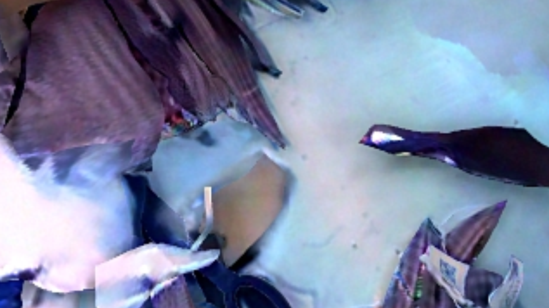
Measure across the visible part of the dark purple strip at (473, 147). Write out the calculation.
True span ~ 4.3 cm
Endpoints: (469, 173), (477, 128)
Span in pixels = sqrt((477 - 469)**2 + (173 - 128)**2) = 46 px
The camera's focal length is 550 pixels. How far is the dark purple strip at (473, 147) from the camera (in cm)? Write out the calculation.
Depth = focal length * true span / span in pixels = 550 * 4.3 / 46 = 51.4 cm
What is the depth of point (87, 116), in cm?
43.9
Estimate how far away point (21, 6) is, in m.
0.371
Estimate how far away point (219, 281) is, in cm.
46.0
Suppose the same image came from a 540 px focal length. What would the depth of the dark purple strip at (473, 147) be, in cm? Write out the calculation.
Depth = focal length * true span / span in pixels = 540 * 4.3 / 46 = 50.5 cm
